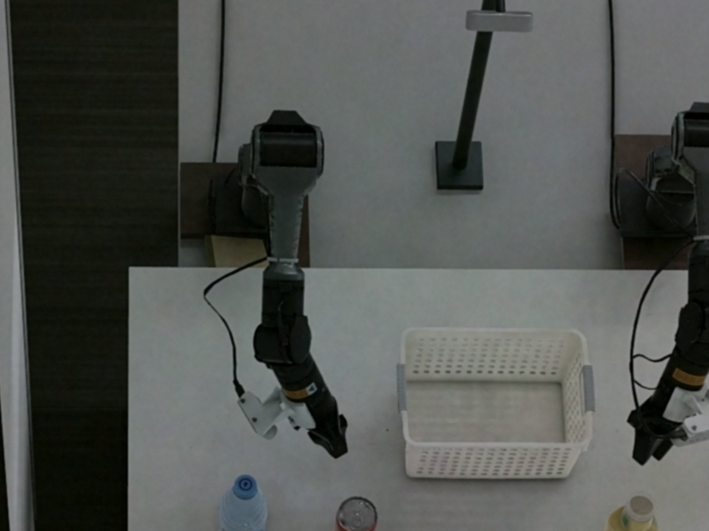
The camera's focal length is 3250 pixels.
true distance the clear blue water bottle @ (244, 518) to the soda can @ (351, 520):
0.5 ft.
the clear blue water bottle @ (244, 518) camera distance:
14.6 ft.
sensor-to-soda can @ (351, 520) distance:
14.5 ft.
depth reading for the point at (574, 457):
14.9 ft.
